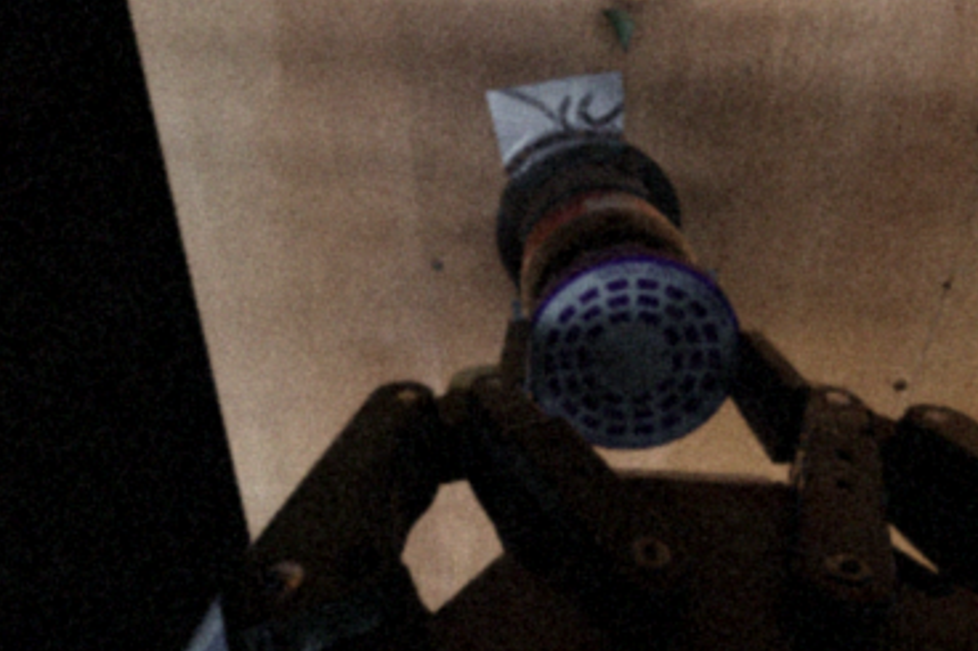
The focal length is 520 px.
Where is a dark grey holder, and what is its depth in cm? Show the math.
Position in the image: (538, 155)
Edge pixels: (500, 207), (661, 168)
Size in pixels = sqrt((661 - 500)**2 + (207 - 168)**2) = 166 px
Real size ~ 9.1 cm
Depth = focal length * real size / size in pixels = 520 * 9.1 / 166 = 28.5 cm
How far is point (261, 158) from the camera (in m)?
0.288
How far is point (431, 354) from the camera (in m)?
0.332
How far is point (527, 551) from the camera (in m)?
0.081
